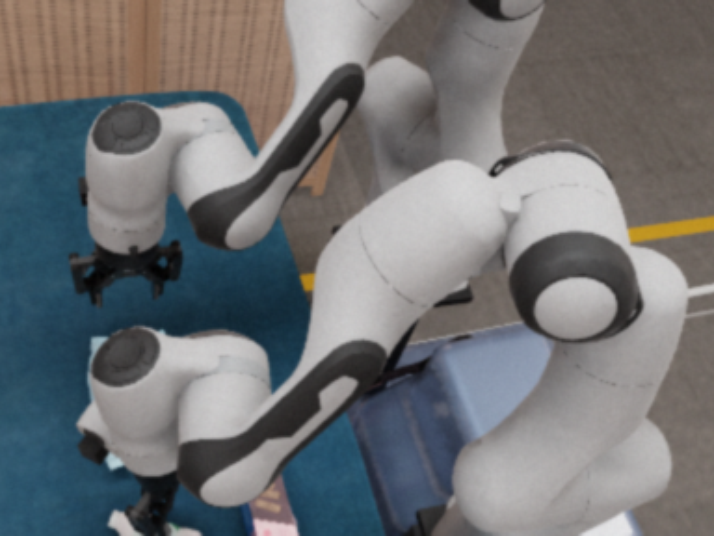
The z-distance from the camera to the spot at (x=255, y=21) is 1980 millimeters.
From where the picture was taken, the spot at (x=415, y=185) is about 807 millimeters away.
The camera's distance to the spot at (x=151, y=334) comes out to 935 millimeters.
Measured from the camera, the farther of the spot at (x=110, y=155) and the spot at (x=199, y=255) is the spot at (x=199, y=255).
